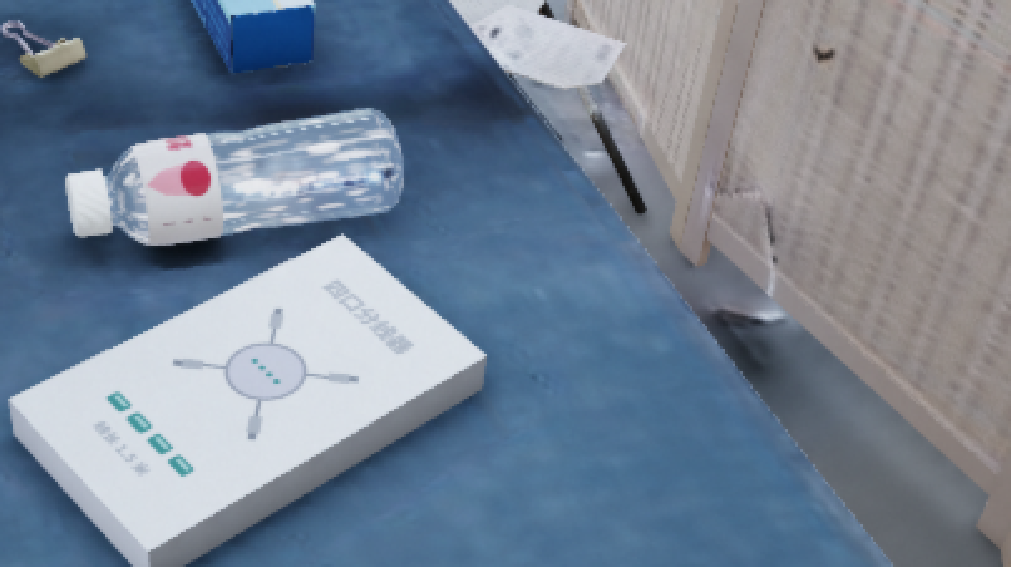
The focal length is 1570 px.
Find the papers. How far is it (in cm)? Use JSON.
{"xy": [563, 68], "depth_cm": 147.3}
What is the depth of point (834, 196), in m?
1.75
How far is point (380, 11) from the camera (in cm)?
101.1
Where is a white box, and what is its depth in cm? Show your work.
Location: (214, 425)
Opposite edges: (70, 498), (413, 295)
Size in the image = √((413 - 70)² + (498 - 295)²) = 399 px
Actual size ≈ 19.2 cm
Depth = focal length × actual size / size in the image = 1570 × 19.2 / 399 = 75.5 cm
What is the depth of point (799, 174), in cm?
179.0
